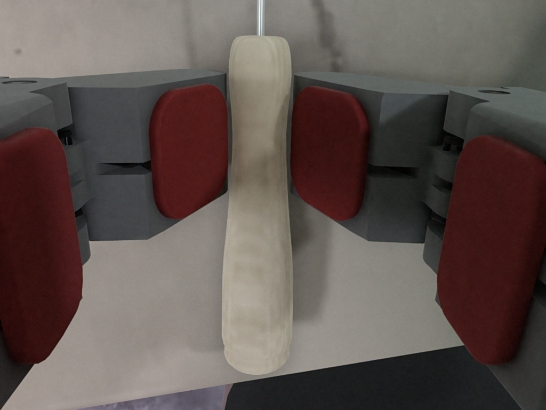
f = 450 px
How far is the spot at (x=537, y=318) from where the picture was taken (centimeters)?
5.6 cm.

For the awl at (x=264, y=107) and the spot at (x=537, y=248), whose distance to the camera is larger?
The awl at (x=264, y=107).

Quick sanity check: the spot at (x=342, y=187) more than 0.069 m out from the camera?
Yes.

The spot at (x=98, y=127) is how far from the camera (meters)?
0.093 m.

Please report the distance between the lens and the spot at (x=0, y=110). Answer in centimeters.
5.8 cm.

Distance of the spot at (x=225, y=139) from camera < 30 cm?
Yes.

